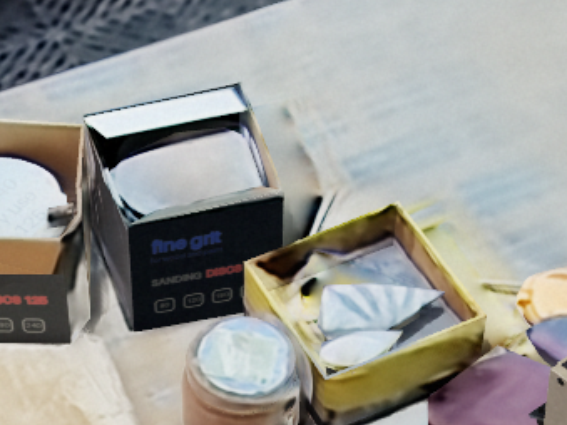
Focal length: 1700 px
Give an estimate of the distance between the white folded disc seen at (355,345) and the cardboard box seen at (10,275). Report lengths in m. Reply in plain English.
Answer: Estimated: 0.26 meters.
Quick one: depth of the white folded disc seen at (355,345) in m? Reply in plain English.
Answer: It's about 1.23 meters away.
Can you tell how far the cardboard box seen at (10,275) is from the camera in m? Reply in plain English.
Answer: 1.25 meters from the camera.
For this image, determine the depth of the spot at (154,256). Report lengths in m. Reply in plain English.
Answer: Maybe 1.27 meters.
